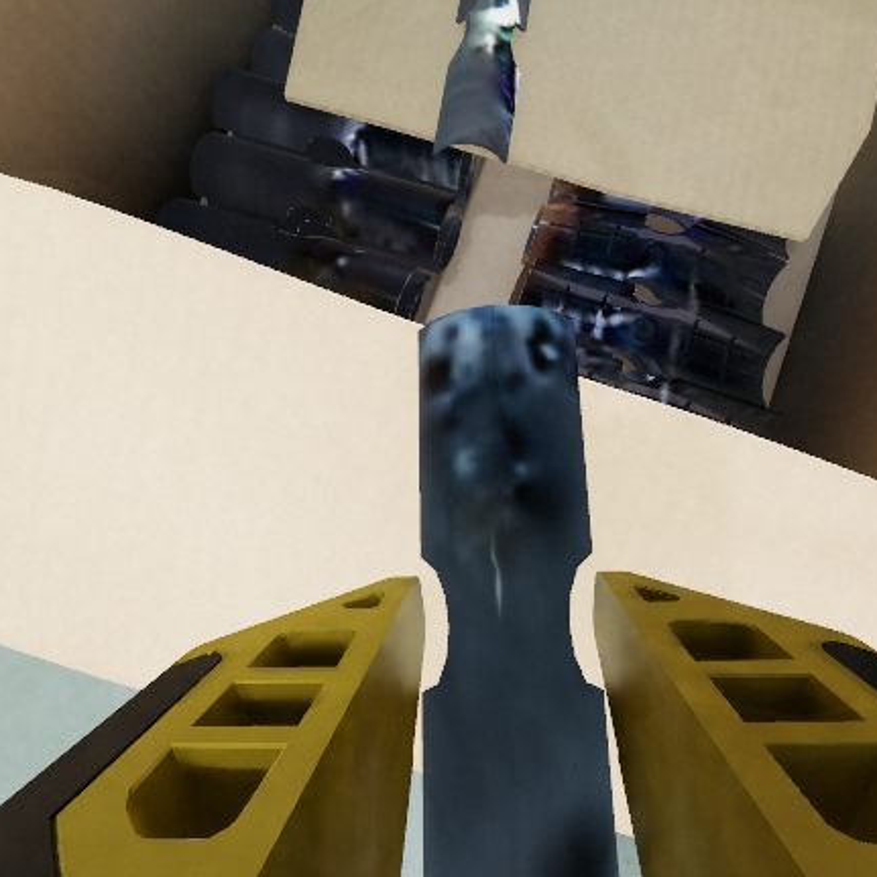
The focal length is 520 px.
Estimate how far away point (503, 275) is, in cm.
26.8
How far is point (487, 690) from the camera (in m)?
0.09
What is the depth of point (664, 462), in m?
0.13
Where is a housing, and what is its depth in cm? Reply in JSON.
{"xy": [552, 861], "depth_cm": 7.9}
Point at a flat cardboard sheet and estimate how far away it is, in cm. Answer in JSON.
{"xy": [709, 84], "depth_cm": 23.6}
